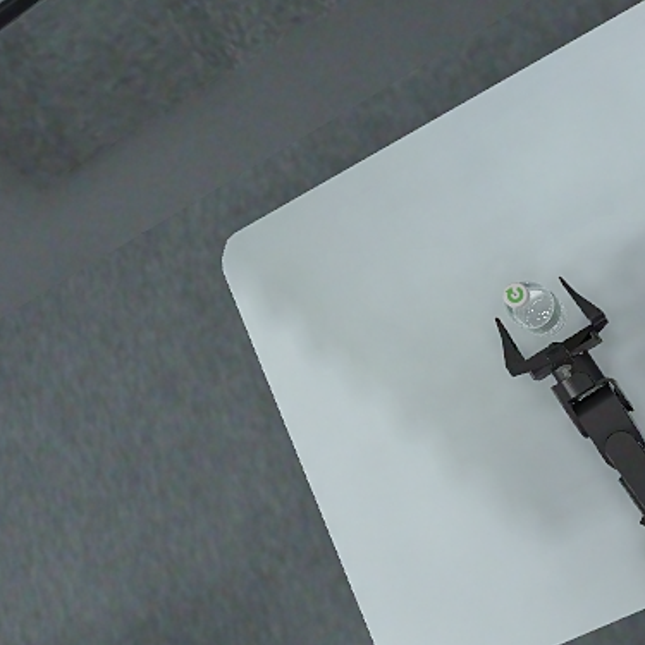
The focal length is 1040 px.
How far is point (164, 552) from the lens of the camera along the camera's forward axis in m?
2.468

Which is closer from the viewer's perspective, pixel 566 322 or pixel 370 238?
pixel 566 322

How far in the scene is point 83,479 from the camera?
2.572 metres

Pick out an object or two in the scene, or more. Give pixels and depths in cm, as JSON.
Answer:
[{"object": "clear water bottle", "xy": [534, 319], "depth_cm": 132.7}]

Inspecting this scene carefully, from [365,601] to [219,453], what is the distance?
0.958m

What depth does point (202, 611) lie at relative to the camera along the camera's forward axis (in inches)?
95.07

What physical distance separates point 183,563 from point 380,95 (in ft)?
3.887

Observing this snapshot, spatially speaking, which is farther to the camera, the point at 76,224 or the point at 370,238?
the point at 76,224

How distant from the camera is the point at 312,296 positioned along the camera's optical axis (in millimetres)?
1629

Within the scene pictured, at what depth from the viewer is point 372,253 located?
5.249ft

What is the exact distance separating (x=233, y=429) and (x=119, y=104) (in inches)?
35.47

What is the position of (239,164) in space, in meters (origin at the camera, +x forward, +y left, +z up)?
(2.513, 0.201, 0.385)

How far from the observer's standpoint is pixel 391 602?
1.528 m

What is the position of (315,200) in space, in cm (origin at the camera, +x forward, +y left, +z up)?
(164.6, 1.1, 19.5)

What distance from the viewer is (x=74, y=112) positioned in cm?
271.3

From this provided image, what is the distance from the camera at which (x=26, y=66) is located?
279.0 centimetres

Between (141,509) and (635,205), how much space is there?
1.493m

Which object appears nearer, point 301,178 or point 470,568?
point 470,568
